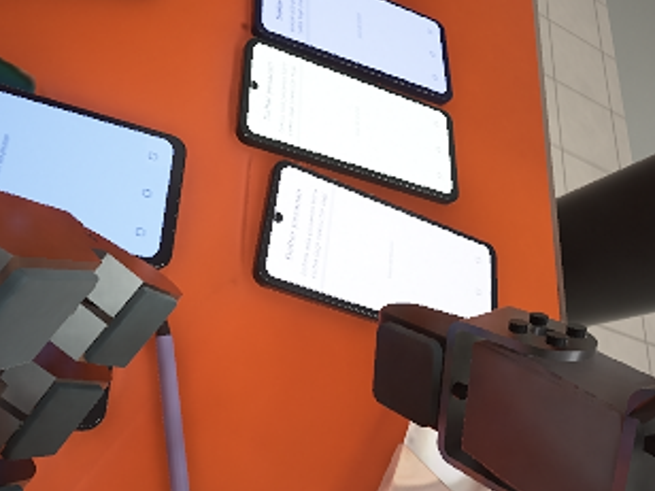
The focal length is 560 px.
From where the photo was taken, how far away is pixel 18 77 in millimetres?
266

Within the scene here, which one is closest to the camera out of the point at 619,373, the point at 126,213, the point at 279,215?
the point at 619,373

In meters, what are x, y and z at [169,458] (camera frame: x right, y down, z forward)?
(-0.071, 0.094, 0.246)

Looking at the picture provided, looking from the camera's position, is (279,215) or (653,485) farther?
(279,215)

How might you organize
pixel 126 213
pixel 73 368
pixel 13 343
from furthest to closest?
1. pixel 126 213
2. pixel 73 368
3. pixel 13 343

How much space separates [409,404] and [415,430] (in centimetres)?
20.0

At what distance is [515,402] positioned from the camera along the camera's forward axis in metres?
0.120

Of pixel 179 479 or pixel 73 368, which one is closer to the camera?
pixel 73 368

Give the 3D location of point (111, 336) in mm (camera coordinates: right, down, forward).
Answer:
(-51, 21, 128)

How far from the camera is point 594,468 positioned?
0.106 m

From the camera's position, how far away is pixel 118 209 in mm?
264

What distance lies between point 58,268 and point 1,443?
0.205 ft

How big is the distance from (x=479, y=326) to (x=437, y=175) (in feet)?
0.915

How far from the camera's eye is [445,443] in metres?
0.136

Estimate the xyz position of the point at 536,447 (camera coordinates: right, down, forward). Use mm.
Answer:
(40, 39, 116)

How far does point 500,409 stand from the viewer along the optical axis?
12.3 centimetres

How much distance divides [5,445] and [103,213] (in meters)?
0.150

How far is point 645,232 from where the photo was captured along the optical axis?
572 millimetres

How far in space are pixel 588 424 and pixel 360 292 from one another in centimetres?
22.3

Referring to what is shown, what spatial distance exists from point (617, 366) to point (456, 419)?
37mm

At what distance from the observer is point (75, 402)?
136mm

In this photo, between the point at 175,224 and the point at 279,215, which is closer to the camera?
the point at 175,224

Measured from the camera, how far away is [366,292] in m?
0.330
